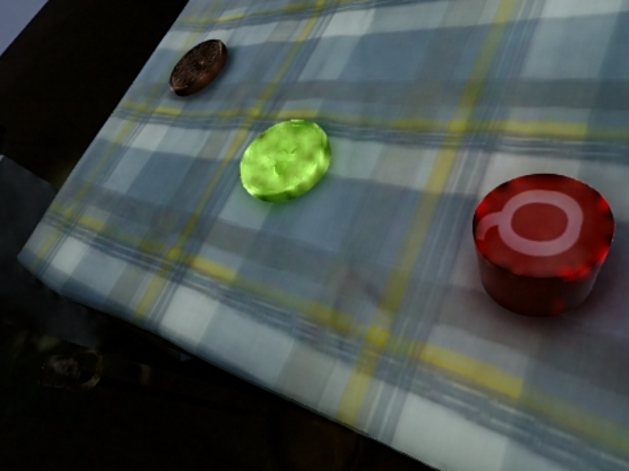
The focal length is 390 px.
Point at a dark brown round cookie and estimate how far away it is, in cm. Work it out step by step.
Pixel: (207, 67)
Endpoints: (174, 91), (223, 42)
Apparent size = √((223 − 174)² + (91 − 42)²) = 69 px
True size ≈ 4.6 cm
Depth = focal length × true size ÷ apparent size = 390 × 4.6 ÷ 69 = 26.0 cm
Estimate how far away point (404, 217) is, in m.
0.14
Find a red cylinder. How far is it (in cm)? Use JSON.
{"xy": [555, 254], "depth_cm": 8.8}
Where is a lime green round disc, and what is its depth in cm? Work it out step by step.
Pixel: (271, 167)
Endpoints: (243, 182), (328, 139)
Apparent size = √((328 − 243)² + (182 − 139)²) = 95 px
True size ≈ 4.5 cm
Depth = focal length × true size ÷ apparent size = 390 × 4.5 ÷ 95 = 18.5 cm
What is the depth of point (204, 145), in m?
0.22
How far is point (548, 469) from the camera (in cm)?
9.4
